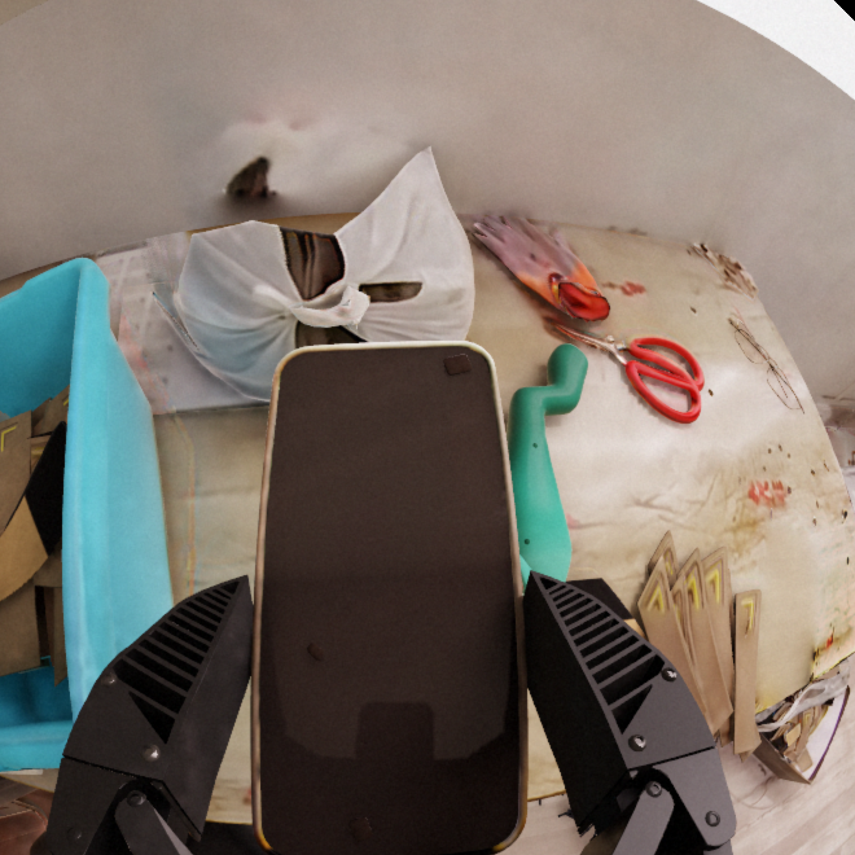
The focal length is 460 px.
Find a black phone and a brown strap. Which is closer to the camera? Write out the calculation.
Black phone: at (377, 653), depth ≈ 11.6 cm
Brown strap: at (710, 667), depth ≈ 29.7 cm
Comparison: 11.6 < 29.7
Answer: black phone
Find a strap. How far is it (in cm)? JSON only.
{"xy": [36, 508], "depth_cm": 24.8}
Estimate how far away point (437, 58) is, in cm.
31.2
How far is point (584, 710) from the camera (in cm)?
8.1
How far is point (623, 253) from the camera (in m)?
0.488
